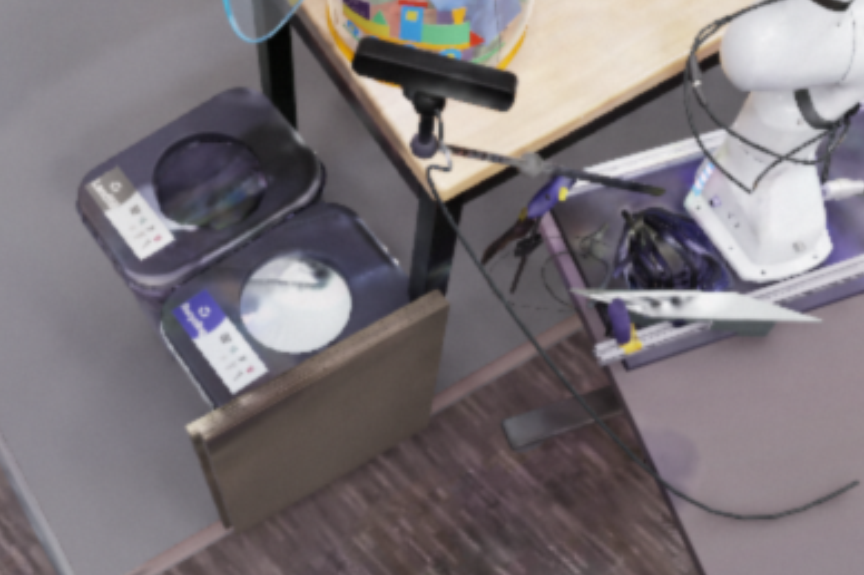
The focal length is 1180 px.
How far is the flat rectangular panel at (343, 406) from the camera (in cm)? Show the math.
True size ~ 49.0 cm
Edges: (207, 482), (440, 354)
Size in pixels = sqrt((440 - 207)**2 + (482 - 354)**2) = 266 px
Depth = focal length * true size / size in pixels = 1180 * 49.0 / 266 = 217.4 cm
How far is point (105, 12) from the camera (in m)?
2.995
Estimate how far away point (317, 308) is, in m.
2.115
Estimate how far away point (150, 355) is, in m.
2.636
